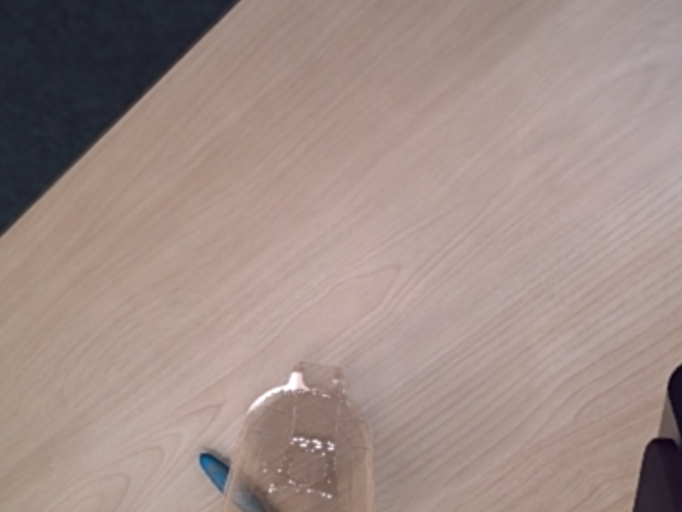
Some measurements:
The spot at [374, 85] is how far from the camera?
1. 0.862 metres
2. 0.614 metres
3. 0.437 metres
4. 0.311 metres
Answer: 3.
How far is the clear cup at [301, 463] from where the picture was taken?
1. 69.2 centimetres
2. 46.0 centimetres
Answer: 2.
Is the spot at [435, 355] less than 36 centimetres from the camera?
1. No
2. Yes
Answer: 1.
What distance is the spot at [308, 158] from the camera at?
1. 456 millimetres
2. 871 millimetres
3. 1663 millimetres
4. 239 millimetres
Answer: 1.
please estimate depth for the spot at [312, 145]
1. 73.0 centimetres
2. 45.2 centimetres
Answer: 2.
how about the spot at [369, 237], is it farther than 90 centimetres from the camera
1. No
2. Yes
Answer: 1.
